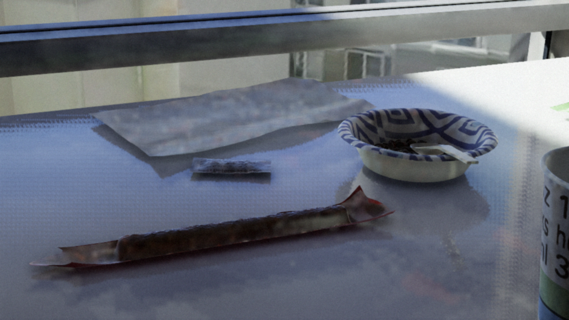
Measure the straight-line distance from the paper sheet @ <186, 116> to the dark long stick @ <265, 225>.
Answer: approx. 31.7 centimeters
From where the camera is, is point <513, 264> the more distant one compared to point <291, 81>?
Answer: nope
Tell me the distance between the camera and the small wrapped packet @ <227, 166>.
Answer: approx. 73.0 centimeters
